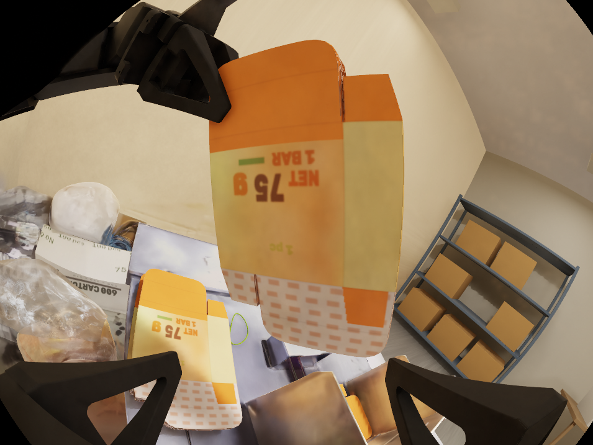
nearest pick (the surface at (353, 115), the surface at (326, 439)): The surface at (353, 115).
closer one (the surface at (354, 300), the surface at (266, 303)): The surface at (354, 300).
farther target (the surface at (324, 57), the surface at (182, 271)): The surface at (182, 271).
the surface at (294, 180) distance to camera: 13.2 cm.
